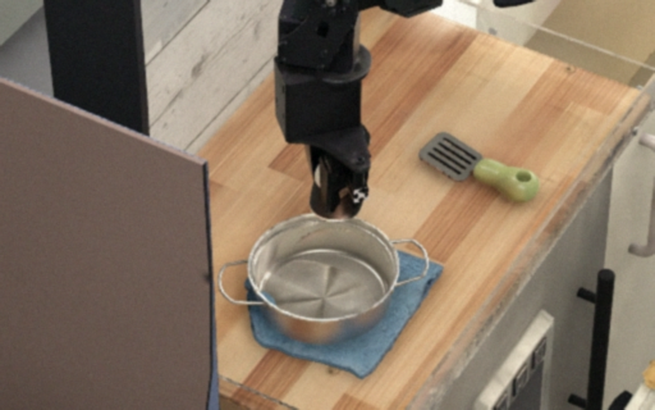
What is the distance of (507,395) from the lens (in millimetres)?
1766

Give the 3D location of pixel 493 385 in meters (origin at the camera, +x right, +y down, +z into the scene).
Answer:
(0.113, 0.123, 1.755)

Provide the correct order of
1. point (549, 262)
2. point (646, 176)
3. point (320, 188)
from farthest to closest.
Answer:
point (646, 176), point (549, 262), point (320, 188)

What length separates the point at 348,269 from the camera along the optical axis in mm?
1663

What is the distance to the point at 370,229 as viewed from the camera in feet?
5.42

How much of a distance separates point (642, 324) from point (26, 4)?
2.525 ft

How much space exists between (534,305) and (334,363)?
0.23 meters

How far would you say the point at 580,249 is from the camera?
1.84m

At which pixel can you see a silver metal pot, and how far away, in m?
(340, 304), 1.642 m

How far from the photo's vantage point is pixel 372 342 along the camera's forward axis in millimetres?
1619

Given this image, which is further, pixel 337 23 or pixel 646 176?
pixel 646 176

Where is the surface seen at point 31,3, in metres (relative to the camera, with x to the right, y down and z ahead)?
(-0.297, -0.202, 2.580)

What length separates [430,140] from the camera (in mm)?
1748

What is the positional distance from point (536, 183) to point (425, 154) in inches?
3.23

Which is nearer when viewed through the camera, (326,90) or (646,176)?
(326,90)

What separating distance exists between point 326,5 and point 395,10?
0.04 m

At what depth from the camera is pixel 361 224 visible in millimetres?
1655

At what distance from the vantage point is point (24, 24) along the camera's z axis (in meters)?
2.65
